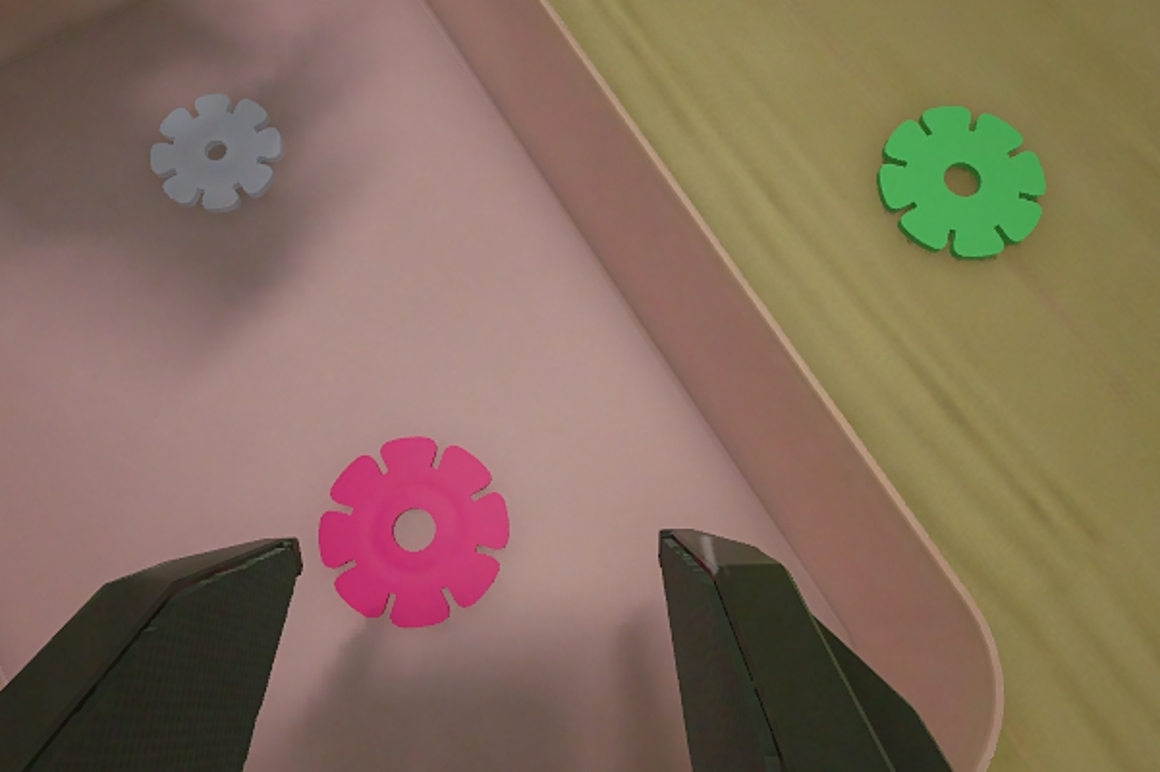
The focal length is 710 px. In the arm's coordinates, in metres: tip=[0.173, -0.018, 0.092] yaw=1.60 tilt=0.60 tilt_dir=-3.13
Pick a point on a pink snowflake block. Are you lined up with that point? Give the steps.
Pink snowflake block: at (423, 593)
Going straight down, the gripper lands at: (507, 563)
Offset right in the image ≈ -0.018 m
Offset up in the image ≈ -0.006 m
Image right, in the arm's axes = (cos(yaw), sin(yaw)) = (cos(1.60), sin(1.60)) = (-0.029, 1.000)
Image up, in the arm's axes = (-sin(yaw), cos(yaw)) = (-1.000, -0.029)
Move = offset right * image right + offset up * image up = -0.018 * (-0.029, 1.000) + (-0.006) * (-1.000, -0.029) = (0.007, -0.018) m
Target = tip + move = (0.173, -0.018) + (0.007, -0.018) = (0.180, -0.036) m
Distance to move = sqrt(0.007^2 + (-0.018)^2) = 0.019 m
Lined up (within 0.02 m)? 0.019 < 0.02, so yes
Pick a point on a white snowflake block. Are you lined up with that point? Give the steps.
White snowflake block: at (249, 120)
Going straight down, the gripper lands at: (507, 563)
Offset right in the image ≈ -0.066 m
Offset up in the image ≈ 0.109 m
Image right, in the arm's axes = (cos(yaw), sin(yaw)) = (cos(1.60), sin(1.60)) = (-0.029, 1.000)
Image up, in the arm's axes = (-sin(yaw), cos(yaw)) = (-1.000, -0.029)
Move = offset right * image right + offset up * image up = -0.066 * (-0.029, 1.000) + 0.109 * (-1.000, -0.029) = (-0.107, -0.069) m
Target = tip + move = (0.173, -0.018) + (-0.107, -0.069) = (0.066, -0.087) m
Distance to move = sqrt((-0.107)^2 + (-0.069)^2) = 0.127 m
Lined up (within 0.02 m)? 0.127 >= 0.02, so no
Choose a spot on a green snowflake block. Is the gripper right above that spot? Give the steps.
Green snowflake block: at (989, 136)
Going straight down, the gripper lands at: (507, 563)
Offset right in the image ≈ 0.122 m
Offset up in the image ≈ 0.107 m
Image right, in the arm's axes = (cos(yaw), sin(yaw)) = (cos(1.60), sin(1.60)) = (-0.029, 1.000)
Image up, in the arm's axes = (-sin(yaw), cos(yaw)) = (-1.000, -0.029)
Move = offset right * image right + offset up * image up = 0.122 * (-0.029, 1.000) + 0.107 * (-1.000, -0.029) = (-0.111, 0.119) m
Target = tip + move = (0.173, -0.018) + (-0.111, 0.119) = (0.062, 0.101) m
Distance to move = sqrt((-0.111)^2 + 0.119^2) = 0.163 m
Lined up (within 0.02 m)? 0.163 >= 0.02, so no
